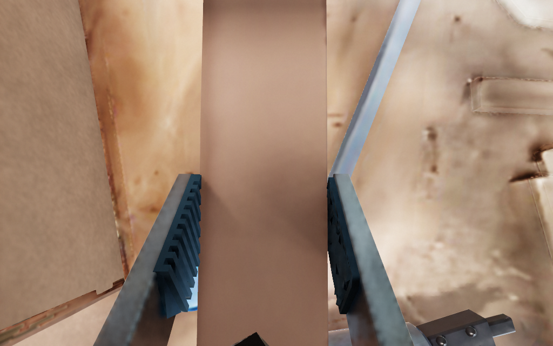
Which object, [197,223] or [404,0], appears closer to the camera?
[197,223]

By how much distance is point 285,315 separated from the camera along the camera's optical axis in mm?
97

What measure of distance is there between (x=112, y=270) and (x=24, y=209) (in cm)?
12.2

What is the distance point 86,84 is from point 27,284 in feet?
0.824

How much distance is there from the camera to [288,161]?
10.0cm

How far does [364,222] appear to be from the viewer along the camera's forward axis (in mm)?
82

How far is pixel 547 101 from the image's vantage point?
340 mm

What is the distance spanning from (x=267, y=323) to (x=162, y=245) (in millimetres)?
50

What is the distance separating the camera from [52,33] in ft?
0.994

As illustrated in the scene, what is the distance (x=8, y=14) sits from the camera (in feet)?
0.816

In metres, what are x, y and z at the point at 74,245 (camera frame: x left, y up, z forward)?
(0.198, -0.070, 0.258)

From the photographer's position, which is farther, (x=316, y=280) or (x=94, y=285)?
(x=94, y=285)

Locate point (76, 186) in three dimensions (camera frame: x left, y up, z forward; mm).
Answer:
(212, -14, 281)

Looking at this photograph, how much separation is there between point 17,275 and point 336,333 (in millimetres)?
287

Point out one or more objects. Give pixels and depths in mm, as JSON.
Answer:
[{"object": "long metal ruler", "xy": [359, 130], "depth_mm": 349}]

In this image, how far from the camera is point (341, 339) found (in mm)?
267

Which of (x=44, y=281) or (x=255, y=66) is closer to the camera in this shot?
(x=255, y=66)

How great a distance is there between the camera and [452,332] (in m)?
0.262
